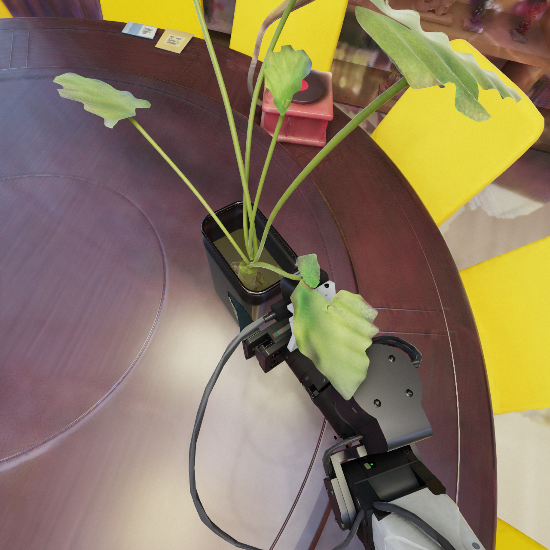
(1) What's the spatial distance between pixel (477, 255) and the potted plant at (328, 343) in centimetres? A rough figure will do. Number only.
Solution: 173
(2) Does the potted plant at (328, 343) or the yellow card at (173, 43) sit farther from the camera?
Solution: yellow card
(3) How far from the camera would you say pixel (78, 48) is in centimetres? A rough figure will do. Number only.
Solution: 80
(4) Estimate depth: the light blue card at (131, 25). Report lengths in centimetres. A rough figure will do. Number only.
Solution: 86
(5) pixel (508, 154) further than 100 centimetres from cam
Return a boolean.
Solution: False
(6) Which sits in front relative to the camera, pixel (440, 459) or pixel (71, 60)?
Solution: pixel (440, 459)
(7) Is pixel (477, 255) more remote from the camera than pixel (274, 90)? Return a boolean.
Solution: True
